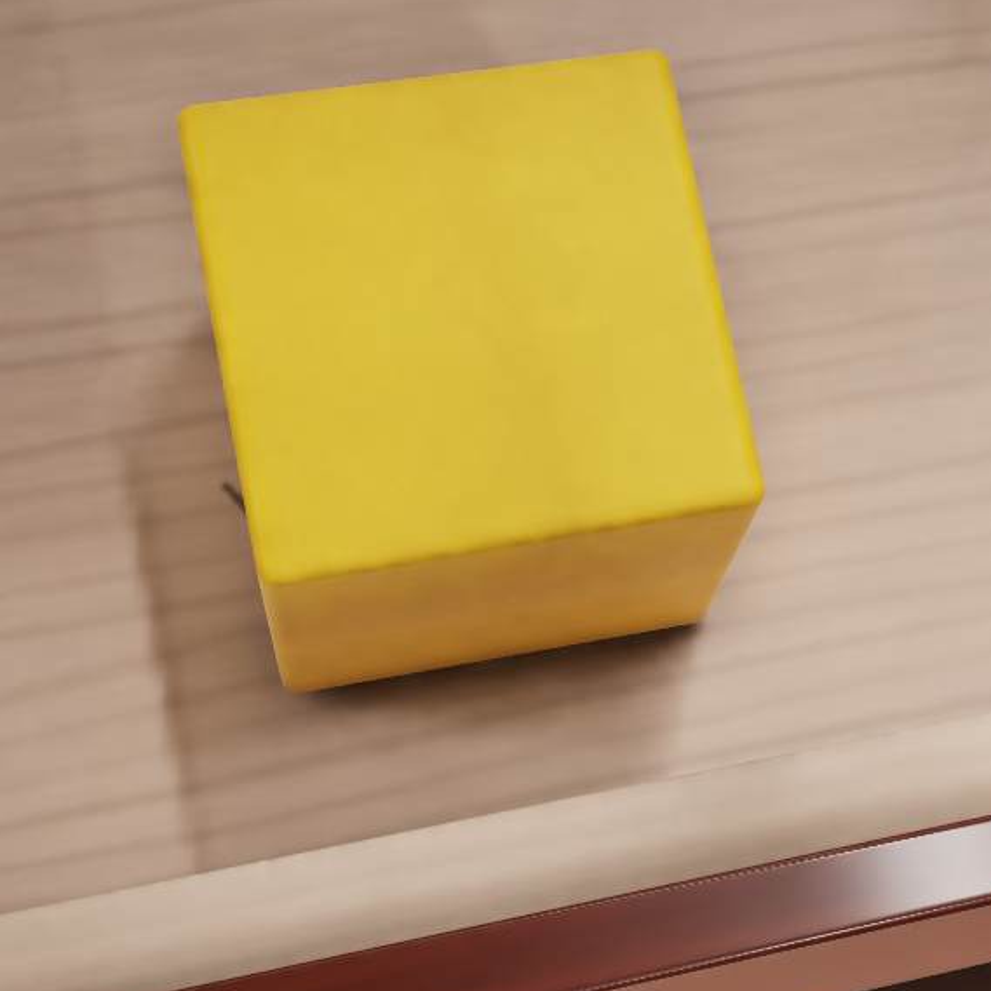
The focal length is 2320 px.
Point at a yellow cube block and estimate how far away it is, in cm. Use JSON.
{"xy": [483, 272], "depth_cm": 22.6}
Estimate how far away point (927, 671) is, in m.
0.276
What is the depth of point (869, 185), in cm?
29.0
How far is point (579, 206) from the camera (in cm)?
22.9
